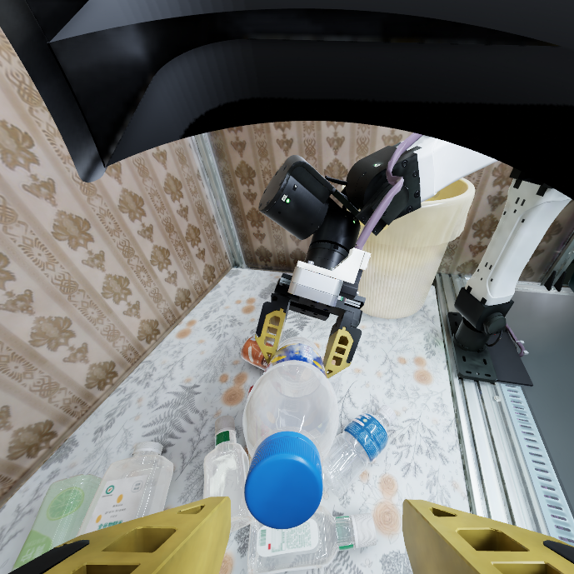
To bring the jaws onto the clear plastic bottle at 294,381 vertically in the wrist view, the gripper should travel 2.5 centimeters up.
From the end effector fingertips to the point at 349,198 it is 32.3 centimeters.
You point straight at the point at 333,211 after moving 2.0 centimeters to the right and 18.2 centimeters up.
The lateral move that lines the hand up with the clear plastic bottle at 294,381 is 1.3 centimeters to the left.
